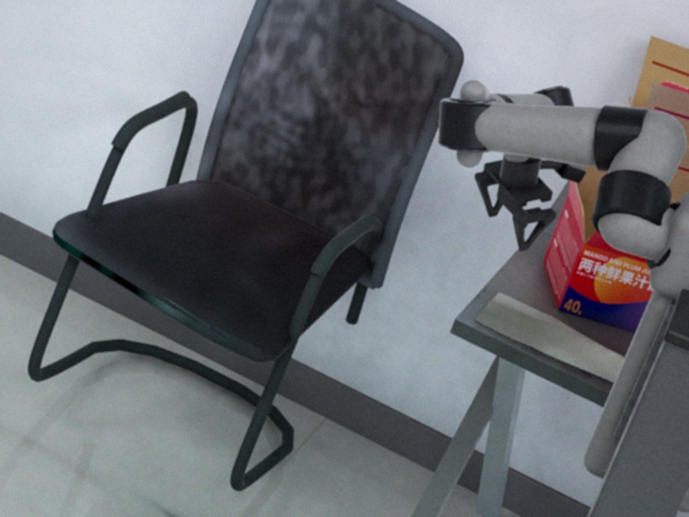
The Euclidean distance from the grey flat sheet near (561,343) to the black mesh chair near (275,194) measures 3.2 ft.
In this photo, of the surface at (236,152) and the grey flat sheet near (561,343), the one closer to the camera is the grey flat sheet near (561,343).
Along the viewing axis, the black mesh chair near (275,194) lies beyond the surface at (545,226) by 3.2 ft.
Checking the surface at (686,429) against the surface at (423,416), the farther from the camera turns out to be the surface at (423,416).
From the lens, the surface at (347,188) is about 16.7 ft away.
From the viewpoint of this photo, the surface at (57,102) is 17.7 ft away.
